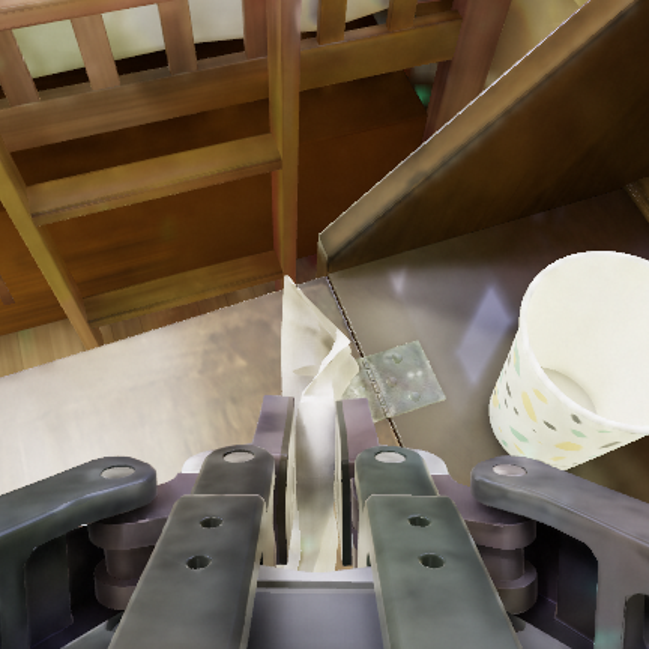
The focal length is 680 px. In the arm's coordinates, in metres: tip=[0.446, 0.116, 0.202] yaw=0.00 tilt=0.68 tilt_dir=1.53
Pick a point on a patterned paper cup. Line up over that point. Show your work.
Patterned paper cup: pixel (589, 376)
Where the gripper would land: (302, 576)
Error right in the picture ≈ 0.162 m
Error up in the picture ≈ 0.105 m
Picture right, in the arm's axes = (cos(yaw), sin(yaw)) = (cos(0.00), sin(0.00)) = (1.000, 0.000)
Picture up, in the arm's axes = (-sin(yaw), cos(yaw)) = (0.000, 1.000)
Move = error right * picture right + error up * picture up = 0.162 * (1.000, 0.000) + 0.105 * (0.000, 1.000) = (0.162, 0.105) m
New position = tip + move = (0.446, 0.116) + (0.162, 0.105) = (0.608, 0.221) m
Length of the move = sqrt(0.162^2 + 0.105^2) = 0.193 m
Lined up before moving (within 0.02 m)? 0.193 >= 0.02, so no
